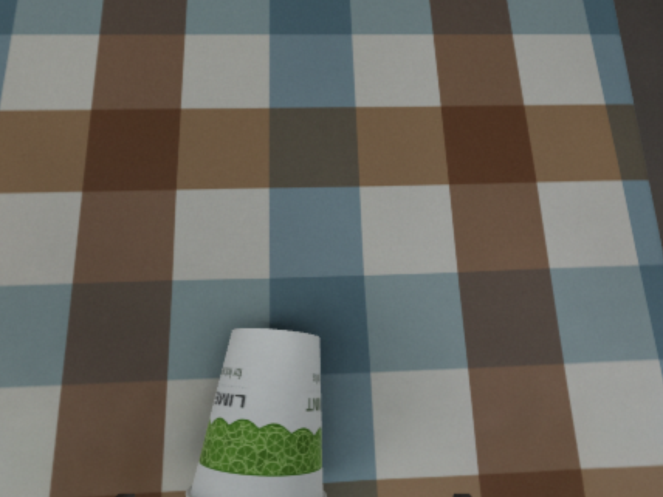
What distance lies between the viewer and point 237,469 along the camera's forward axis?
17.7 cm

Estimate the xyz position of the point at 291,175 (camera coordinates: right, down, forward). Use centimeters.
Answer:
(-2.9, -5.3, 27.4)

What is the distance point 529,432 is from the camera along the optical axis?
0.247 meters

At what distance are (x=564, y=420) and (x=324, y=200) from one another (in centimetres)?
21.3

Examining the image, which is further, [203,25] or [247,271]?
[203,25]

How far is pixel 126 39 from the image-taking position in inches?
11.42

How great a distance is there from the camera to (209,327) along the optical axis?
25.1 cm

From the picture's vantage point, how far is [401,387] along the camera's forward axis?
248 mm

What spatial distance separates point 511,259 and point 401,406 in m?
0.126

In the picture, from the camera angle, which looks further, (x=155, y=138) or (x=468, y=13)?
(x=468, y=13)

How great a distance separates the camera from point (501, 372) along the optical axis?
253 millimetres

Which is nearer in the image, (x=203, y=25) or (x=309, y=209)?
(x=309, y=209)

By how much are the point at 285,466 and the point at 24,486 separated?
17.1 centimetres

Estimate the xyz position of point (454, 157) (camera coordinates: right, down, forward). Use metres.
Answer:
(0.090, -0.068, 0.283)

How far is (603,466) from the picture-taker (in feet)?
0.802

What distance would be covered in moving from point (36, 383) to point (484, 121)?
1.157 feet

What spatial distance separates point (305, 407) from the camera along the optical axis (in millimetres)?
196

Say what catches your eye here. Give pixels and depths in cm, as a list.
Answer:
- white green paper cup [279, 466]: 17.9 cm
